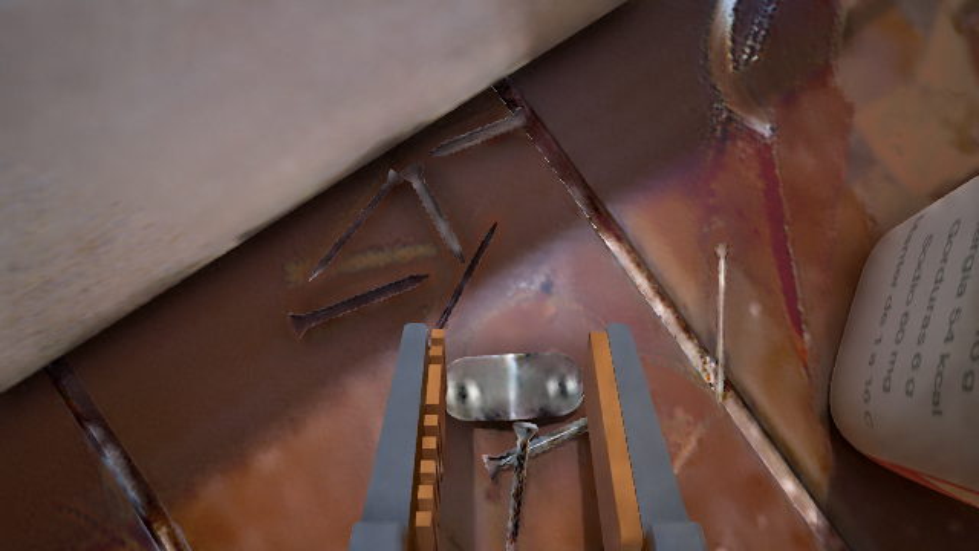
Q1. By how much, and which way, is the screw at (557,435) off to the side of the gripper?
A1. Right: 1.1 cm

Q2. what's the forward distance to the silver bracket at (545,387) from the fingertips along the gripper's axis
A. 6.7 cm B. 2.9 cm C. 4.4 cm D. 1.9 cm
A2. D

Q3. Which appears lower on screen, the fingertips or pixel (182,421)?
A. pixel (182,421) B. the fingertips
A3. A

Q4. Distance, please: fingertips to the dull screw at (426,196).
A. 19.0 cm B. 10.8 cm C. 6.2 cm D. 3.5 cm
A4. C

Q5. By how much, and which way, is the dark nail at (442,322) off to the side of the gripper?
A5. Left: 1.6 cm

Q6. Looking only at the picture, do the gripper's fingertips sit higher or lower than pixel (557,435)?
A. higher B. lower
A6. A

